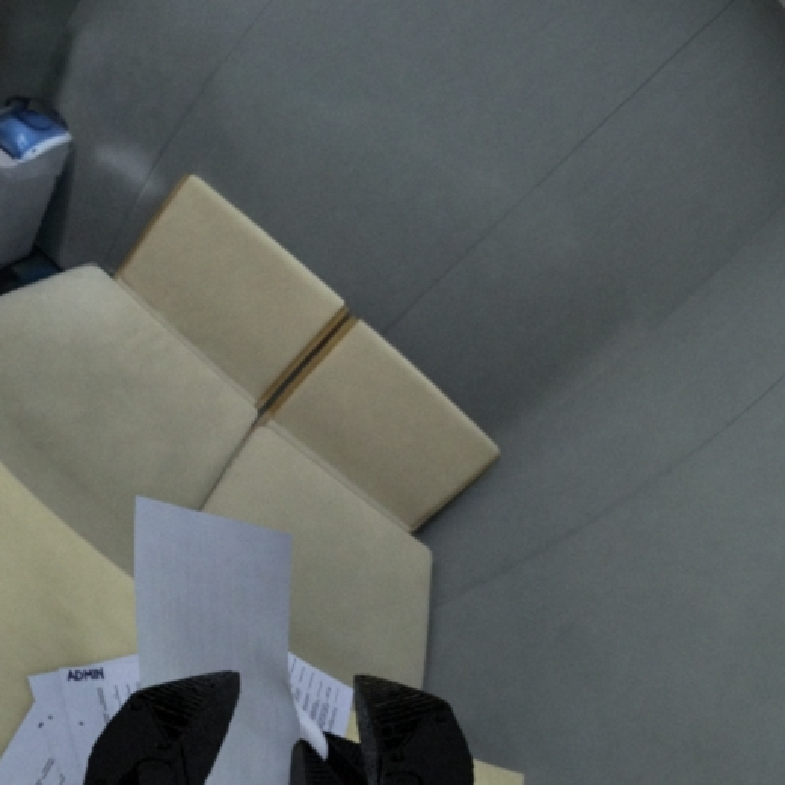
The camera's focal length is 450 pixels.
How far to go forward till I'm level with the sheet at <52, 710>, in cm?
17.2 centimeters.

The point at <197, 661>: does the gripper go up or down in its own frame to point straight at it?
Down.

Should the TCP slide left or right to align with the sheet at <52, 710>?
Left.

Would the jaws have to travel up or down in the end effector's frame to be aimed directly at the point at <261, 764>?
Down.

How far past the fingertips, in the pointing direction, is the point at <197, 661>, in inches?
4.1 inches.

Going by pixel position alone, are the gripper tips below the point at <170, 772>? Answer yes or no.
No.

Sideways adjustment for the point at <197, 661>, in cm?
Left 7.5 centimeters.

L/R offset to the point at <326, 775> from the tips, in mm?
Right 13 millimeters.

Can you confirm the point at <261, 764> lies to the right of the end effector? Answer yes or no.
No.

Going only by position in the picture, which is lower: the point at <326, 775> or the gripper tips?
The point at <326, 775>.

